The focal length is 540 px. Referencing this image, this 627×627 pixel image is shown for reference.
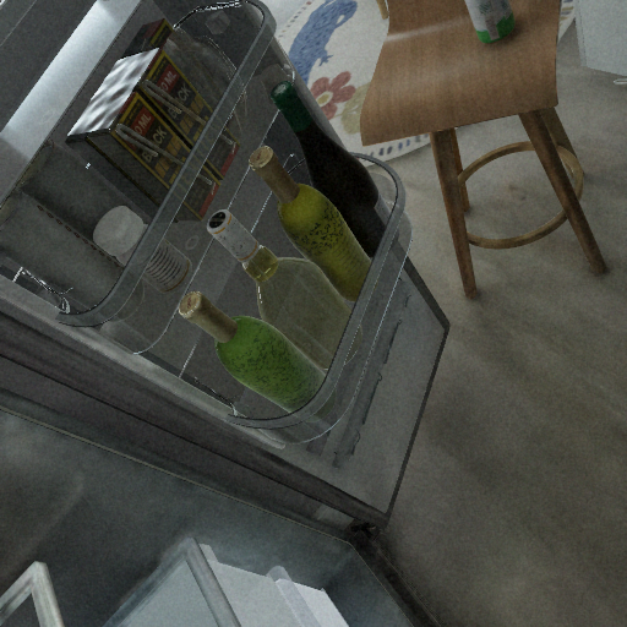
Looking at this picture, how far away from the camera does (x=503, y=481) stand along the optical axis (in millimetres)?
1160

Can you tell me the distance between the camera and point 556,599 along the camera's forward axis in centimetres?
101.3

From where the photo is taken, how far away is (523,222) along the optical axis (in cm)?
145.8

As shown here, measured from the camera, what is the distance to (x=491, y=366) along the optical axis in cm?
130.1

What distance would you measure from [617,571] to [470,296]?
679 mm

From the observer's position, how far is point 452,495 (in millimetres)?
1198

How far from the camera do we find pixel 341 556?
1.091 metres

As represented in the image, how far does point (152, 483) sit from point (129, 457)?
0.188ft

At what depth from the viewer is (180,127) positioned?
0.550 metres

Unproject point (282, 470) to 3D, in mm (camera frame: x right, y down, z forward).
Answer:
(-47, 236, 812)

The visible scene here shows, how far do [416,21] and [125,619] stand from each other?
1189 millimetres

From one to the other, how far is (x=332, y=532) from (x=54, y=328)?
76.7 centimetres

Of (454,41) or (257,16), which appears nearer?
(257,16)

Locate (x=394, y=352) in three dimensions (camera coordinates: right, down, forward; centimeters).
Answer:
(15.8, 7.5, 105.3)

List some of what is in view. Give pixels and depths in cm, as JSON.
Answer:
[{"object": "green bottle", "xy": [289, 379], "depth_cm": 60.9}, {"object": "tea carton", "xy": [154, 64], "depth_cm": 51.9}, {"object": "wooden stool", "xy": [421, 70], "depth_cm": 102.5}]

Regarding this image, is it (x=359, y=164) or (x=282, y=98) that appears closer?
(x=282, y=98)

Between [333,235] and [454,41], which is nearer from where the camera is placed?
[333,235]

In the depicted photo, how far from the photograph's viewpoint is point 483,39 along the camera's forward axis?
0.962m
